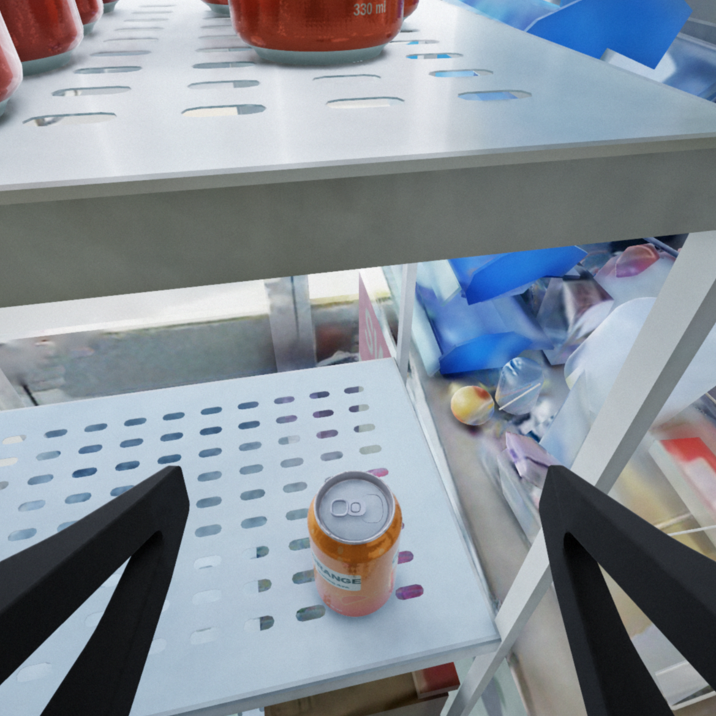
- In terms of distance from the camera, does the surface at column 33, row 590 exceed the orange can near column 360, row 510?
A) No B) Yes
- A
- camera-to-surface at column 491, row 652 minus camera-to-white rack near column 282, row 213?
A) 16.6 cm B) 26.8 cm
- B
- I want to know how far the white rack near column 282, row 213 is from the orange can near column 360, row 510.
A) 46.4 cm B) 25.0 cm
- B
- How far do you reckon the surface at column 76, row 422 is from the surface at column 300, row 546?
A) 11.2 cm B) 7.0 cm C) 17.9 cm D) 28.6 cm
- D
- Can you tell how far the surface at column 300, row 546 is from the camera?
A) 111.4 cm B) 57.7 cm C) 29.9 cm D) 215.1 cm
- B
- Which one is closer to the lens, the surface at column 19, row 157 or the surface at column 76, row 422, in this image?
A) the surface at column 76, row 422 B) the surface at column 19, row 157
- B
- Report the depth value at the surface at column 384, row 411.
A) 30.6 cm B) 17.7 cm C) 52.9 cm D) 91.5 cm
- C
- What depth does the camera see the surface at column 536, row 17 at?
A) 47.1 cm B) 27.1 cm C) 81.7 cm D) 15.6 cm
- A
